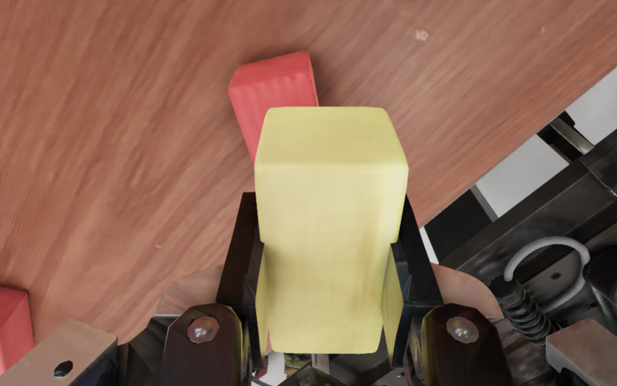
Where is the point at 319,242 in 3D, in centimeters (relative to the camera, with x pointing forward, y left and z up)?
(8.1, -0.2, -1.0)

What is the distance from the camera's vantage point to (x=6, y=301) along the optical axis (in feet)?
0.727

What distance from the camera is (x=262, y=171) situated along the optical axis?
7.2 centimetres

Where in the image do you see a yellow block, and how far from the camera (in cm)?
(341,249), 8.2 cm

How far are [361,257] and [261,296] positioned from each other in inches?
0.90

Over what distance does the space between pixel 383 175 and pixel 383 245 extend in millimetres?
18

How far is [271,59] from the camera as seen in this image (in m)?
0.153

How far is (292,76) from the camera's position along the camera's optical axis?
13.1cm

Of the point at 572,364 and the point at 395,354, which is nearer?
the point at 572,364

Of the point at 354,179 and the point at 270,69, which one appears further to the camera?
the point at 270,69

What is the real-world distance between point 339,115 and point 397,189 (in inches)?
0.98

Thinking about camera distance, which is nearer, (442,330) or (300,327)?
(442,330)

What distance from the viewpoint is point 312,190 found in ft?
0.242

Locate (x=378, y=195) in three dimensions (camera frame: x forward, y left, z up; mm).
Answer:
(74, -14, -1)

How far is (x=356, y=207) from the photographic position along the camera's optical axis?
0.076 metres

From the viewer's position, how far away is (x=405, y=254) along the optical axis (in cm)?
7.9

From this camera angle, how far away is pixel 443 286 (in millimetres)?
76

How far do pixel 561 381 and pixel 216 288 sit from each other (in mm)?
59
